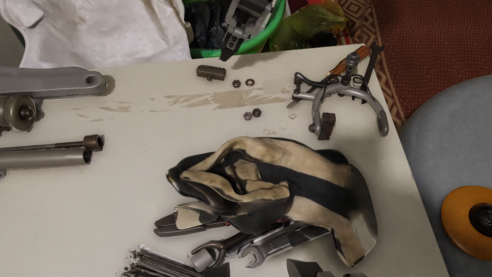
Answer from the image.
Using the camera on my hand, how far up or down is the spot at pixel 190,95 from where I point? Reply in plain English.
Roughly 0.157 m up.

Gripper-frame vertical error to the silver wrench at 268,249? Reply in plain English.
The up/down offset of the silver wrench at 268,249 from the tool axis, in the gripper's own frame, is 0.027 m down.

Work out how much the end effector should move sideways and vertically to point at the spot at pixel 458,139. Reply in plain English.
Correction is 0.292 m to the right and 0.096 m up.

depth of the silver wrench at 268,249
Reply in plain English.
Around 0.380 m.

